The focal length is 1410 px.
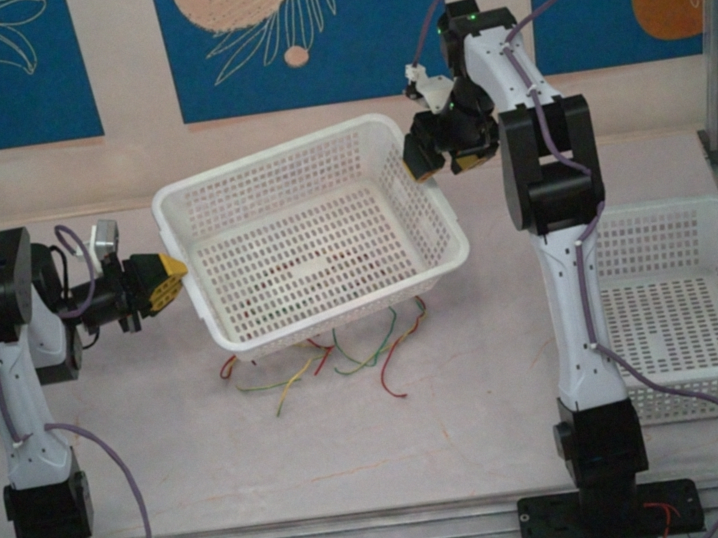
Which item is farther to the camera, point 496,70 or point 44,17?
point 44,17

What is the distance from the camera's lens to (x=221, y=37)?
2.087 metres

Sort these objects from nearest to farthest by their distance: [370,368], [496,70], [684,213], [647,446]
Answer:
[496,70] → [647,446] → [370,368] → [684,213]

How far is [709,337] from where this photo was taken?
5.876ft

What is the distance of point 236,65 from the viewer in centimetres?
211.6

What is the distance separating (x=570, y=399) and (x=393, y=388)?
14.42 inches

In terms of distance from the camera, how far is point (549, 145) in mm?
1416

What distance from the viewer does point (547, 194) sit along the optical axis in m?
1.436

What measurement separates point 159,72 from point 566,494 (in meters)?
0.927

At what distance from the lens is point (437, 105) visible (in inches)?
68.96

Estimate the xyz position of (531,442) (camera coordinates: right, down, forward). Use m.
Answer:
(0.207, 0.208, 1.695)

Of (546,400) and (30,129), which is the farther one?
(30,129)

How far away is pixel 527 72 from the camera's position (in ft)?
4.904

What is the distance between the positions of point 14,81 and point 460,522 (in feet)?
3.263

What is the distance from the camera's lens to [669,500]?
61.63 inches

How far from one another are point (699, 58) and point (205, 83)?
0.745 metres

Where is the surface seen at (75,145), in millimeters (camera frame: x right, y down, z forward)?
(-440, -191, 2191)
